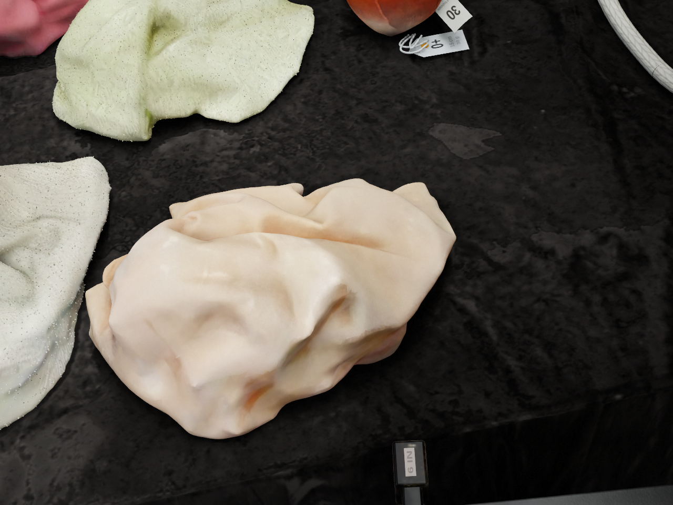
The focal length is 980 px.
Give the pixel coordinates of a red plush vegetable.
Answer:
(397, 13)

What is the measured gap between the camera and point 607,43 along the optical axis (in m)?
0.776

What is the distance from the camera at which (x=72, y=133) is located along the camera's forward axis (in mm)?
772

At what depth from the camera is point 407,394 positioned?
2.041ft

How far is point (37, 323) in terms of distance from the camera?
2.031ft

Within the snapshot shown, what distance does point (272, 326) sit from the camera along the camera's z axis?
562 mm

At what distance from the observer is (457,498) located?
692 mm

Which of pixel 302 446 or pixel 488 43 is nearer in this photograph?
pixel 302 446

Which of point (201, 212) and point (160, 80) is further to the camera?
point (160, 80)

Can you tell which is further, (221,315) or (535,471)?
(535,471)

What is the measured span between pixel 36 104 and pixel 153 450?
32.6cm

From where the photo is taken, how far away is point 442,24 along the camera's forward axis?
0.806 m

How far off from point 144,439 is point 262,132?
258 millimetres

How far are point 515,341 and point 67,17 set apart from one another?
46.7 centimetres

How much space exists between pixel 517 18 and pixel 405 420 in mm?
364

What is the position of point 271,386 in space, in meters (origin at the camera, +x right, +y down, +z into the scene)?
(-0.039, 0.080, 0.592)

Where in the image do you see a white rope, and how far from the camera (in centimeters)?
[609, 8], 78.3 centimeters

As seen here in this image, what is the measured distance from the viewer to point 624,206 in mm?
686

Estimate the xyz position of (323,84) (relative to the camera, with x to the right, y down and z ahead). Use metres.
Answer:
(-0.010, -0.133, 0.780)
